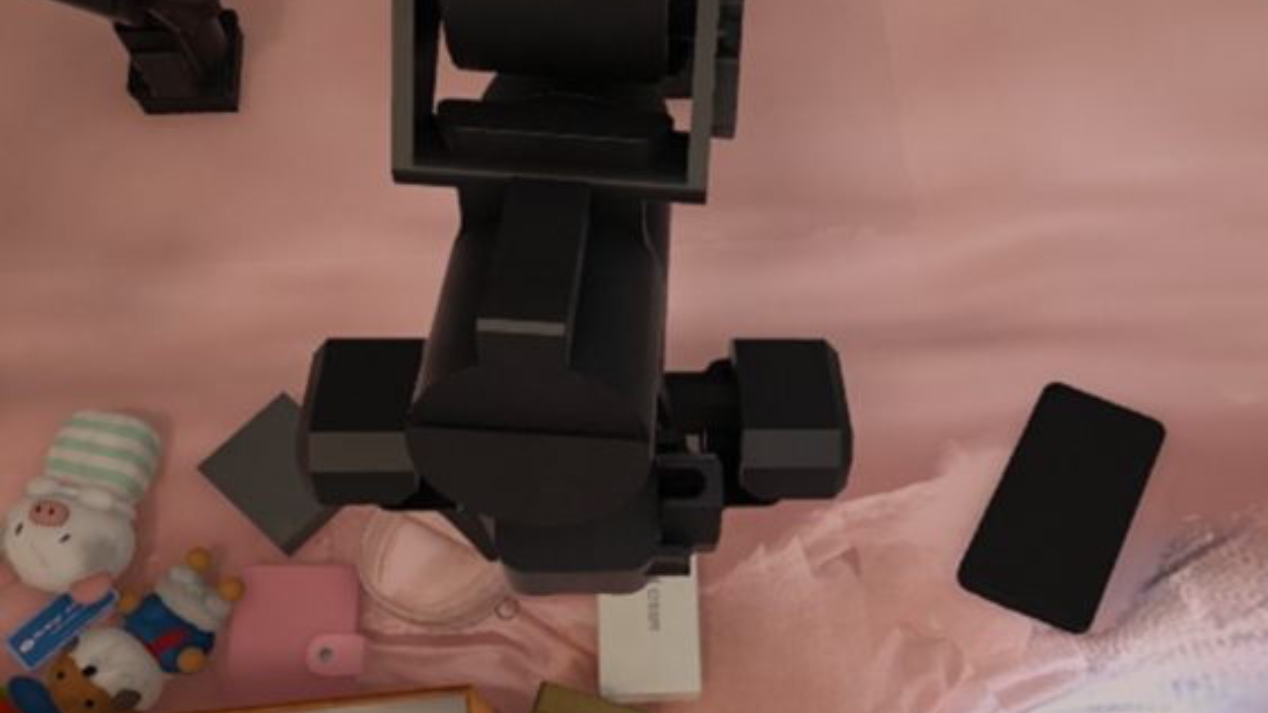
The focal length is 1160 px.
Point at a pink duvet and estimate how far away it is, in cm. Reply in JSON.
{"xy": [1008, 77], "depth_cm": 77.2}
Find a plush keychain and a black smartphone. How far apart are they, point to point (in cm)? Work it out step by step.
Plush keychain: pixel (113, 655), depth ≈ 60.5 cm
Black smartphone: pixel (1028, 552), depth ≈ 61.1 cm
Offset in the image plane ≈ 48.0 cm
Depth offset = 61.1 − 60.5 = 0.6 cm
Distance = √(offset in the image plane² + depth offset²) = √(48.0² + 0.6²) = 48.0 cm
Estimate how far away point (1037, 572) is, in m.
0.604
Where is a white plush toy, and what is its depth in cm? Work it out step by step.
Location: (88, 522)
Edge pixels: (53, 591), (102, 409)
Apparent size = √((102 − 53)² + (591 − 409)²) = 188 px
Real size ≈ 10.4 cm
Depth = focal length × real size ÷ apparent size = 1160 × 10.4 ÷ 188 = 64.2 cm
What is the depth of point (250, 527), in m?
0.674
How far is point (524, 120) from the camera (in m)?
0.277
